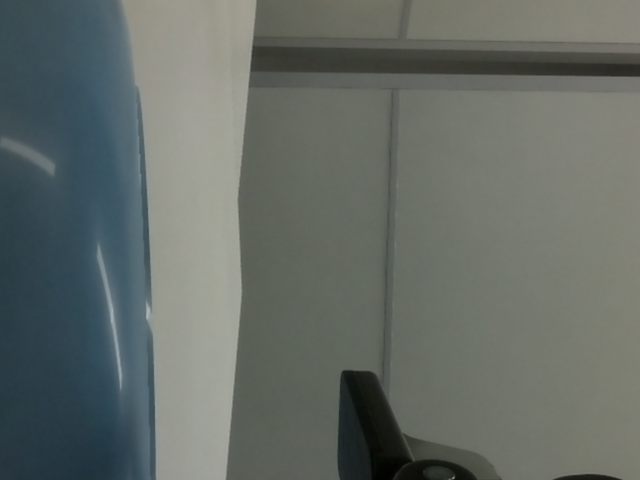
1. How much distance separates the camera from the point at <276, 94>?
183.2cm
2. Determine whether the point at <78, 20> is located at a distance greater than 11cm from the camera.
yes
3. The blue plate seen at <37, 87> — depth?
12.7cm
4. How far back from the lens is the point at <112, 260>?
13.0cm
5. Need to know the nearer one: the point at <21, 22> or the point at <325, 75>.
the point at <21, 22>
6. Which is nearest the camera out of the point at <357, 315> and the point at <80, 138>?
the point at <80, 138>
